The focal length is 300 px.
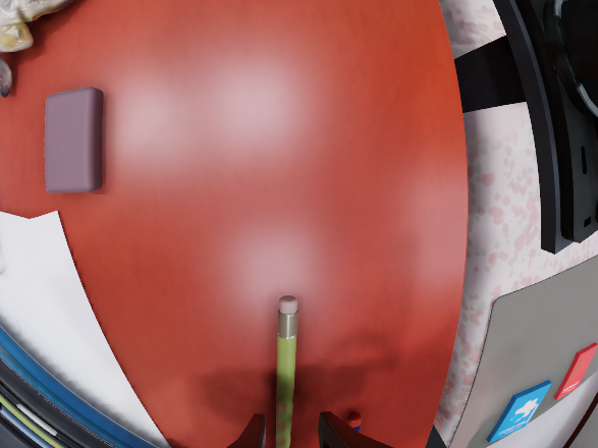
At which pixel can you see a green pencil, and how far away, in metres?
(287, 362), 0.111 metres

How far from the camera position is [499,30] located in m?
0.404

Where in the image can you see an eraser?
[84, 151]

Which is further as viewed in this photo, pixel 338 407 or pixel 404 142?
pixel 338 407

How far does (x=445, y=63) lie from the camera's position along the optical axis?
0.101m

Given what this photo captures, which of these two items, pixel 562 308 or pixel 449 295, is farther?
pixel 562 308

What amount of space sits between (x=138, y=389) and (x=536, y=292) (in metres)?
0.765

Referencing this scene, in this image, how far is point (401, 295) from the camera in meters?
0.119

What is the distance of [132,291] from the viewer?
106 millimetres

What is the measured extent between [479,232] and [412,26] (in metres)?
0.546

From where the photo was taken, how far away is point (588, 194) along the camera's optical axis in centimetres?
11.0

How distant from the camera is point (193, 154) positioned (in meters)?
0.098

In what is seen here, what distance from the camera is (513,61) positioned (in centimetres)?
12.9

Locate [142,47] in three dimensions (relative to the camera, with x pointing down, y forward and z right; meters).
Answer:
(-0.067, 0.087, -0.057)

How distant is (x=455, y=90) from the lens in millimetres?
103

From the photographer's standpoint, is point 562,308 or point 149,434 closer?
point 149,434

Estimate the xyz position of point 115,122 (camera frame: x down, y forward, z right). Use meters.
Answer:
(-0.038, 0.092, -0.068)

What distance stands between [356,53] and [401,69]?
19mm

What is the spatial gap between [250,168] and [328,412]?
11.0 cm

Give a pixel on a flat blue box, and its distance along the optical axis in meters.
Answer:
(527, 407), 0.623 meters
